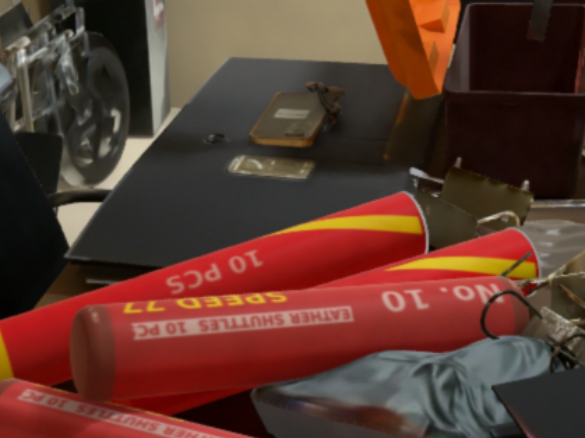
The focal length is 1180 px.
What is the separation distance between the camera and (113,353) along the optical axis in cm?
88.5

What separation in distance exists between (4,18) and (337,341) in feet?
7.570

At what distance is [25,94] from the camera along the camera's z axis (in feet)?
9.478

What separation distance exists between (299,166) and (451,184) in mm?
197

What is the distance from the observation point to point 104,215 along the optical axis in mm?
1281

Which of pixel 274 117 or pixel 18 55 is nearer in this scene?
pixel 274 117

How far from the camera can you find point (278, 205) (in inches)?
51.33

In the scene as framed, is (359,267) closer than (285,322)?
No

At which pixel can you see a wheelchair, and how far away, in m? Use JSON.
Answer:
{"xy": [17, 50], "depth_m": 2.798}

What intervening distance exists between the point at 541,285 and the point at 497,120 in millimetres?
297

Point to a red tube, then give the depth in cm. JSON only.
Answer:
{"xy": [222, 357], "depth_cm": 92.2}

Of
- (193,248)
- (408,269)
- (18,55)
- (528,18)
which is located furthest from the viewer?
(18,55)

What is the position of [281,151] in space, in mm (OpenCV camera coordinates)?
(-14, -82, 1433)

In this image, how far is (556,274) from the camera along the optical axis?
1087mm

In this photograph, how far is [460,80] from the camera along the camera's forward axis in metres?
1.522

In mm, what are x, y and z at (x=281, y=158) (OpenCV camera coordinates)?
(-13, -72, 1409)

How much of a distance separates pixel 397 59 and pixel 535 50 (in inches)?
15.31

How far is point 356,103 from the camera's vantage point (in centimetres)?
157.9

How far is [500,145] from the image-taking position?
135.9 cm
